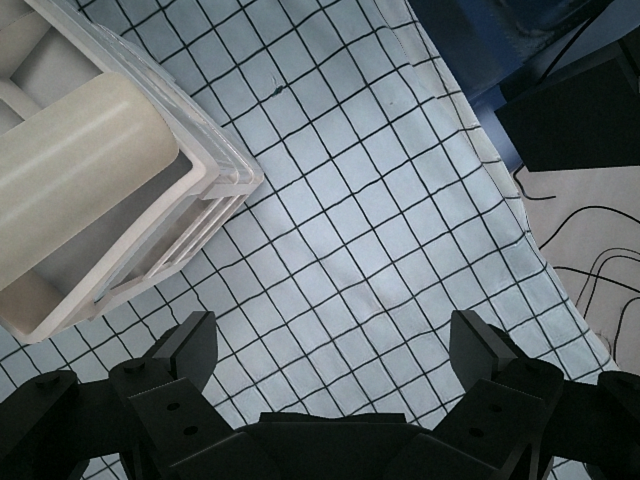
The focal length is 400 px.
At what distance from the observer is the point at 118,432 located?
9.8 centimetres

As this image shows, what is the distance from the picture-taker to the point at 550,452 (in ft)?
0.313

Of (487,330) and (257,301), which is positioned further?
(257,301)

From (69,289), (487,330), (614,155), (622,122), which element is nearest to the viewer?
(487,330)

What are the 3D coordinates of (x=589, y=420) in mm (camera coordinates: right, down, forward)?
(62, 41, 91)

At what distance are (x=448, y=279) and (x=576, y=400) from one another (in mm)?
399

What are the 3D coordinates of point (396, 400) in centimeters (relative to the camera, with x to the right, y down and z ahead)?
(9.7, 20.3, 50.3)

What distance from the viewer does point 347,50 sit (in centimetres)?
43.7

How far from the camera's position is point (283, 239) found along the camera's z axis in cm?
47.7

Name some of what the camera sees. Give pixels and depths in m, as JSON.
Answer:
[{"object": "cream-white cylinder", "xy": [38, 215], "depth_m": 0.205}]

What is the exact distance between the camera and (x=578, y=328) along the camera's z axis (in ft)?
1.590

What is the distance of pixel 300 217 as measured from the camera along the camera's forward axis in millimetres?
473

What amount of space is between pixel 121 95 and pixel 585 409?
0.242 metres

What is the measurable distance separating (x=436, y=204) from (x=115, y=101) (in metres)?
0.355

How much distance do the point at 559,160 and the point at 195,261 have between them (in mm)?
603

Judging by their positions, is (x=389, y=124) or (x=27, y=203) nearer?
(x=27, y=203)

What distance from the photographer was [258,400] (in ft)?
1.668

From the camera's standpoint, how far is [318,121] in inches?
18.05
